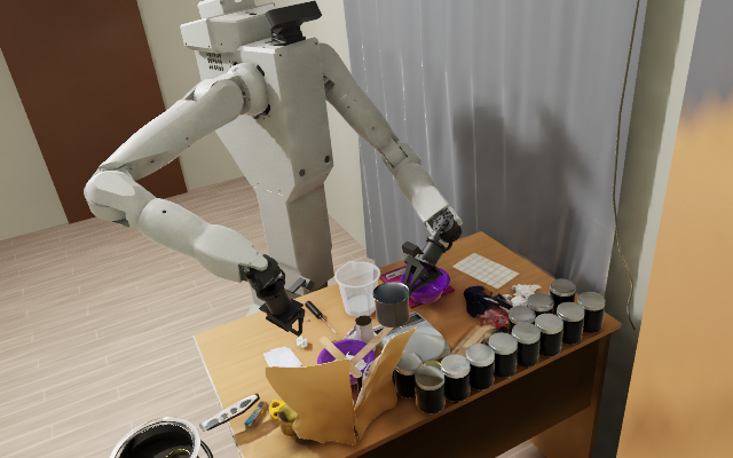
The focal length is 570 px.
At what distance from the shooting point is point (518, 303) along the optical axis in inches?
68.64

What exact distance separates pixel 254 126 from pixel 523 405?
1.180 meters

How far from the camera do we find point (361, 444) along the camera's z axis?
4.533ft

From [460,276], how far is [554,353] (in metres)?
0.466

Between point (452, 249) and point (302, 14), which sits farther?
point (452, 249)

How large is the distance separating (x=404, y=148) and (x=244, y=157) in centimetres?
53.7

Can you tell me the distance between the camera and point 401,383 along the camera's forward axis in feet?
4.837

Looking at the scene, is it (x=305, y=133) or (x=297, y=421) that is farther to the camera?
(x=305, y=133)

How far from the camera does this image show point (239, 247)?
133.2 centimetres

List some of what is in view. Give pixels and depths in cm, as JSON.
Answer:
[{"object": "dark candle jar", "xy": [502, 365], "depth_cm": 150.6}, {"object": "kraft paper bag", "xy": [330, 416], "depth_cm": 137.2}, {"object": "metal pouring pot", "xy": [397, 313], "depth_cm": 151.9}]

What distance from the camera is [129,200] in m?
1.362

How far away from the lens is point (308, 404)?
135.1 cm

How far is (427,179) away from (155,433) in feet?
3.387

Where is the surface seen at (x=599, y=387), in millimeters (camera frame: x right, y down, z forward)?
(732, 498, 1802)

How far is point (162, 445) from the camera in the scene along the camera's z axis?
1.436m

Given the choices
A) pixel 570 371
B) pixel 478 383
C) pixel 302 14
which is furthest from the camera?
pixel 570 371

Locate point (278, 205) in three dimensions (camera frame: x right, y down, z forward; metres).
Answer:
(-0.292, -0.078, 1.914)

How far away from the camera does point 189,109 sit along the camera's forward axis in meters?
1.549
